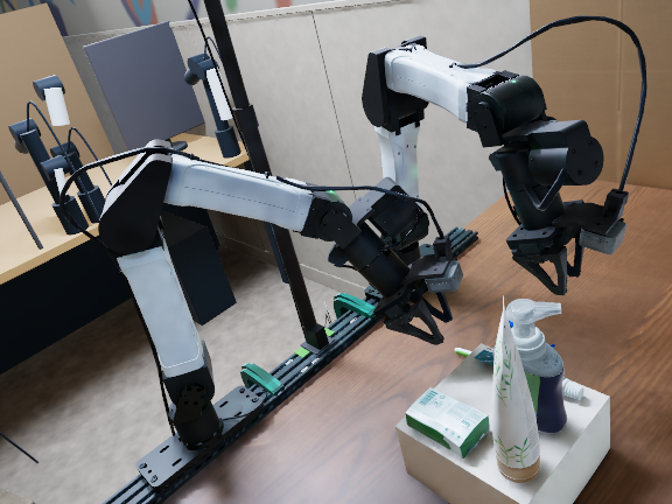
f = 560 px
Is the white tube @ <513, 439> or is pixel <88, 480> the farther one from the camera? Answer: pixel <88, 480>
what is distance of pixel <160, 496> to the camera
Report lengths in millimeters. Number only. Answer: 814
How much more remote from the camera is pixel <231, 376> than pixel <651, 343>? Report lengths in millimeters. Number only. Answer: 1350
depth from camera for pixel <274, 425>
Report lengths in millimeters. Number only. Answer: 893
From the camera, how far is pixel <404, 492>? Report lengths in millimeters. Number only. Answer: 733
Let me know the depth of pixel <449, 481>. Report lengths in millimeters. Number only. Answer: 675
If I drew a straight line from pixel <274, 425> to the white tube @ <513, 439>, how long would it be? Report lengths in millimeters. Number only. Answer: 440
